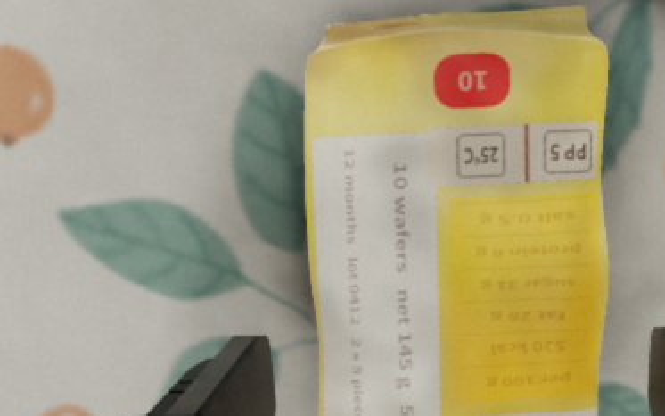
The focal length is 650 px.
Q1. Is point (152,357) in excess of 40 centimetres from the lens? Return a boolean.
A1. false

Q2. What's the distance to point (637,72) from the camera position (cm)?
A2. around 15 centimetres

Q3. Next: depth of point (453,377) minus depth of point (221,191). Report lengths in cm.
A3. around -3 centimetres

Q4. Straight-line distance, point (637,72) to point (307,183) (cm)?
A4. around 9 centimetres

